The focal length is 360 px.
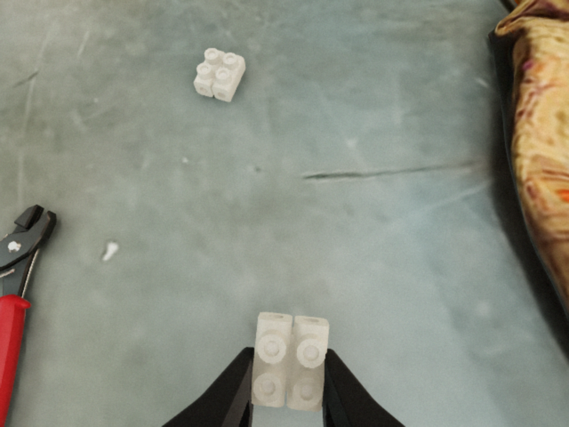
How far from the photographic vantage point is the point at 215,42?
8.49 inches

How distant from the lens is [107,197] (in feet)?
0.603

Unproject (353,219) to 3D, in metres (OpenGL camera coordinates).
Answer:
(0.034, -0.003, -0.176)

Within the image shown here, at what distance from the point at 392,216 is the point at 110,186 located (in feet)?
0.477

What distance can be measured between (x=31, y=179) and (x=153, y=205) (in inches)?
2.70

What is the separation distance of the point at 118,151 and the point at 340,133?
0.396 feet

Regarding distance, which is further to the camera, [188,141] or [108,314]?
[188,141]

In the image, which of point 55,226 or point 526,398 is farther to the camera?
point 55,226

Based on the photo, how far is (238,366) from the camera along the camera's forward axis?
9.2cm

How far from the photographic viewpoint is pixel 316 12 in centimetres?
22.1

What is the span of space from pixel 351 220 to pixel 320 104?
0.069 meters

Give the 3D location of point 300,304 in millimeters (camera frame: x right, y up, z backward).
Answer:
(7, -42, -164)

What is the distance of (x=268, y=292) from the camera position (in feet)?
0.544

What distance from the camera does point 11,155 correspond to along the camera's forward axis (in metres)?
0.193

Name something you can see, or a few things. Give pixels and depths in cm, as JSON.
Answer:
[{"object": "white connector", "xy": [219, 74], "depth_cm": 19.0}]

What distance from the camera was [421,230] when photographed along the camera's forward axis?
0.570ft

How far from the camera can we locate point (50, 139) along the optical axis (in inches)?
7.72

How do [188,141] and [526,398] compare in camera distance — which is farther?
[188,141]
